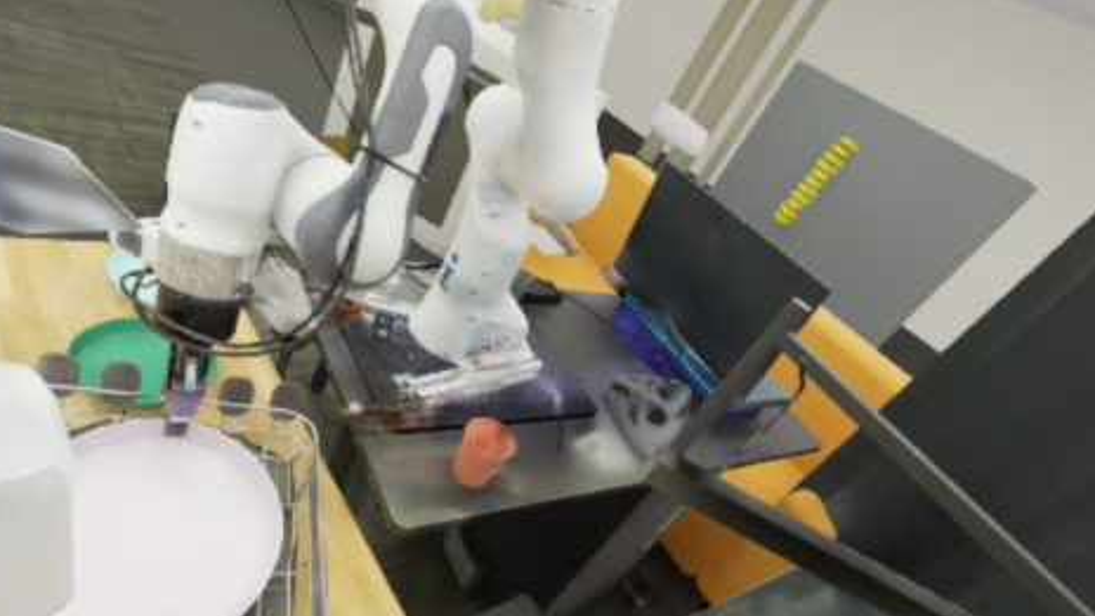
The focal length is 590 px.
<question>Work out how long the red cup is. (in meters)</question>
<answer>0.102</answer>
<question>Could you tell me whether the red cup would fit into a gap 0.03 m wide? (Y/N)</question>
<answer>N</answer>
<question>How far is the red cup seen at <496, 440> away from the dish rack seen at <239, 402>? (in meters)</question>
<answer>0.360</answer>
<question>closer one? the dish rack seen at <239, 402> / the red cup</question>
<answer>dish rack</answer>
